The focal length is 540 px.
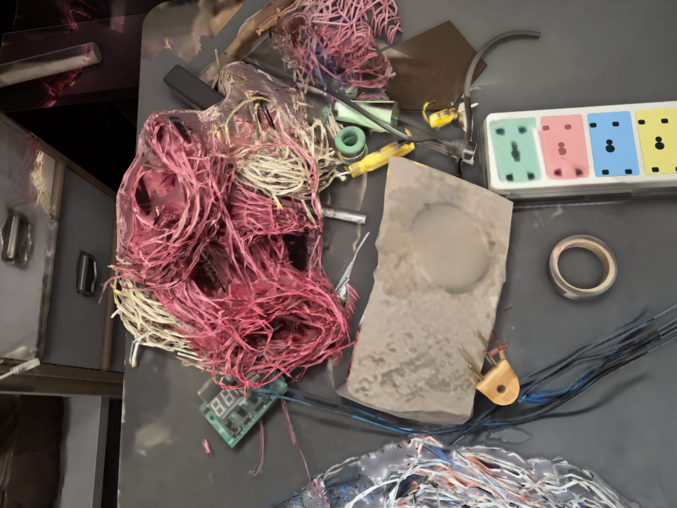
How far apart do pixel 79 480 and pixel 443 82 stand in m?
0.98

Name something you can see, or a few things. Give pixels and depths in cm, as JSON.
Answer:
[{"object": "grey stone slab", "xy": [426, 263], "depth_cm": 52.0}, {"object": "tape roll", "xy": [601, 247], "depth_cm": 51.8}]

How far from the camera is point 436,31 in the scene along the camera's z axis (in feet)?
2.05

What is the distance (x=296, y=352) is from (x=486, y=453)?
0.20 metres

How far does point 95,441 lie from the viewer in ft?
3.47

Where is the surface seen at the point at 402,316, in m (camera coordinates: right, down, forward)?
(0.061, 0.059, 0.511)

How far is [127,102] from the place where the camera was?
1.02 metres

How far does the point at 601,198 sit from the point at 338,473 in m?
0.37

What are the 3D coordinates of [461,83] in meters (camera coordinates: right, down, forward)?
(0.137, -0.190, 0.602)

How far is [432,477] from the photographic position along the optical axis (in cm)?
47.6

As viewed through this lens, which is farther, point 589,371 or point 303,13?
point 303,13

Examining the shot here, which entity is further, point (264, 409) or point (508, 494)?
point (264, 409)

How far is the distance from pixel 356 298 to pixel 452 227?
12.0cm

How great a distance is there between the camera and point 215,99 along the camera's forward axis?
615 millimetres

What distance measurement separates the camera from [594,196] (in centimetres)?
53.5

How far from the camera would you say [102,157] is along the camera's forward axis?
1.30 metres

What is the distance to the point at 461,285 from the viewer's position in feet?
1.67

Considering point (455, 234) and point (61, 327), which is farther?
point (61, 327)
